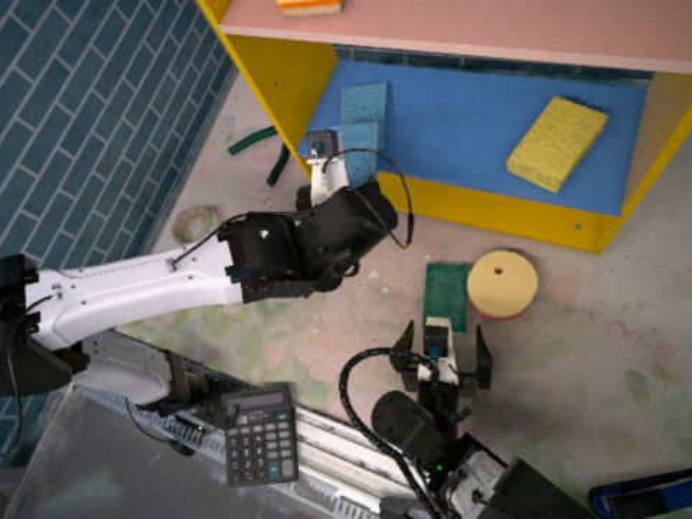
[INFO] farther one between the dark green side cutters located at (245, 144) and the pale yellow disc located at (513, 276): the dark green side cutters
[INFO] sensor-to-dark grey calculator located at (260, 423) distance: 29 inches
[INFO] measured distance the dark green side cutters located at (245, 144) to point (224, 214): 6 inches
